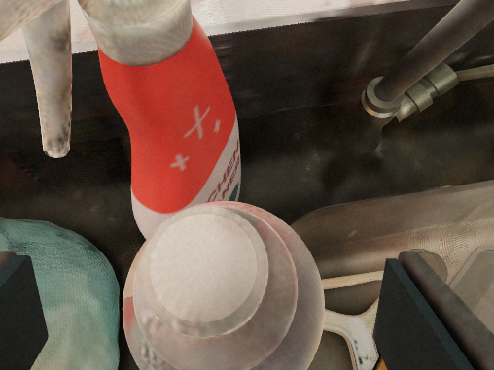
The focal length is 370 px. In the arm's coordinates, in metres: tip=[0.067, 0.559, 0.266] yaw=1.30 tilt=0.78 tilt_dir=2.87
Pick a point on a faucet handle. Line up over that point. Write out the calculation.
Faucet handle: pixel (441, 73)
Spot straight below the gripper: (224, 323)
Offset right in the image ≈ 0.165 m
Offset up in the image ≈ 0.176 m
Image right, in the arm's axes = (cos(yaw), sin(yaw)) = (cos(1.30), sin(1.30)) = (0.267, 0.964)
Image up, in the arm's axes = (-sin(yaw), cos(yaw)) = (-0.964, 0.267)
Move = offset right × image right + offset up × image up = 0.165 × (0.267, 0.964) + 0.176 × (-0.964, 0.267) = (-0.126, 0.206) m
Target = tip + move = (0.067, 0.559) + (-0.126, 0.206) = (-0.059, 0.765) m
Length of the move = √((-0.126)² + 0.206²) = 0.241 m
Lined up before the move (within 0.02 m)? 0.241 ≥ 0.02, so no
